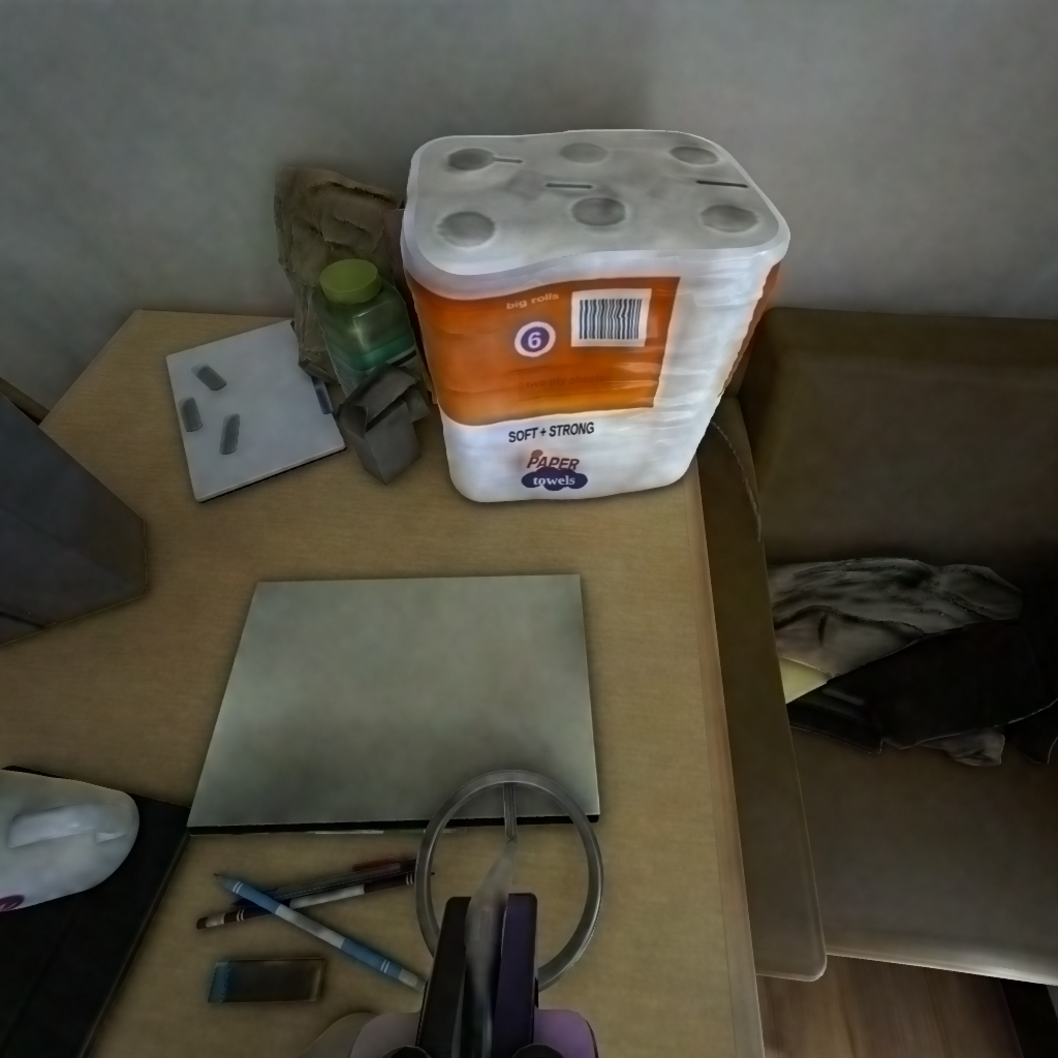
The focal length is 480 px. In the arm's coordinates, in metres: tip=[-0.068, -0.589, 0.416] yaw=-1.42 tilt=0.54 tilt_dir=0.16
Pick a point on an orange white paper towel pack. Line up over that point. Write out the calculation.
Orange white paper towel pack: pixel (519, 292)
Where the gripper would land: (519, 858)
Offset right in the picture ≈ 0.001 m
Offset up in the picture ≈ 0.371 m
Picture right, in the arm's axes = (cos(yaw), sin(yaw)) = (cos(-1.42), sin(-1.42)) = (0.150, -0.989)
Picture up, in the arm's axes = (-sin(yaw), cos(yaw)) = (0.989, 0.150)
Move = offset right · picture right + offset up · picture up = 0.001 · (0.150, -0.989) + 0.371 · (0.989, 0.150) = (0.367, 0.055) m
Goal = tip + move = (-0.068, -0.589) + (0.367, 0.055) = (0.299, -0.534) m
Length of the move = √(0.367² + 0.055²) = 0.371 m
Already lined up (within 0.02 m)? 0.371 ≥ 0.02, so no
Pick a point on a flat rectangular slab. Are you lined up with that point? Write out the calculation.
Flat rectangular slab: pixel (299, 724)
Where the gripper would land: (519, 858)
Offset right in the picture ≈ -0.204 m
Offset up in the picture ≈ 0.102 m
Picture right, in the arm's axes = (cos(yaw), sin(yaw)) = (cos(-1.42), sin(-1.42)) = (0.150, -0.989)
Picture up, in the arm's axes = (-sin(yaw), cos(yaw)) = (0.989, 0.150)
Move = offset right · picture right + offset up · picture up = -0.204 · (0.150, -0.989) + 0.102 · (0.989, 0.150) = (0.070, 0.217) m
Goal = tip + move = (-0.068, -0.589) + (0.070, 0.217) = (0.002, -0.372) m
Length of the move = √(0.070² + 0.217²) = 0.228 m
Lined up (within 0.02 m)? 0.228 ≥ 0.02, so no
